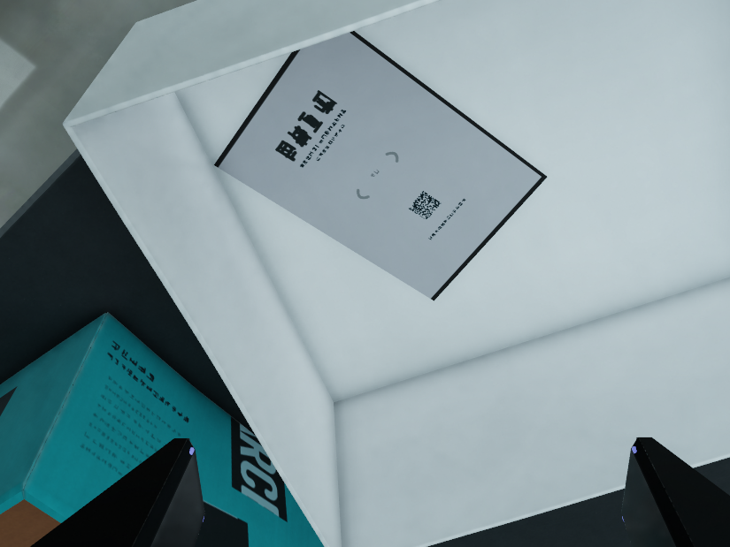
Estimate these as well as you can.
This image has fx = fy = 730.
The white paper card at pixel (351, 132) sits 421 mm from the camera.
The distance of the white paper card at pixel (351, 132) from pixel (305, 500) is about 206 mm.
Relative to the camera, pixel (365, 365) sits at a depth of 518 mm.
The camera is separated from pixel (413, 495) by 444 mm.
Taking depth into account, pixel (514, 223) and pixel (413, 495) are 180 mm apart.
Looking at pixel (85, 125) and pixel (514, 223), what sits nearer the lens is pixel (85, 125).
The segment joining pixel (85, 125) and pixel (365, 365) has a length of 285 mm.
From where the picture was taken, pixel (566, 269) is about 483 mm away.
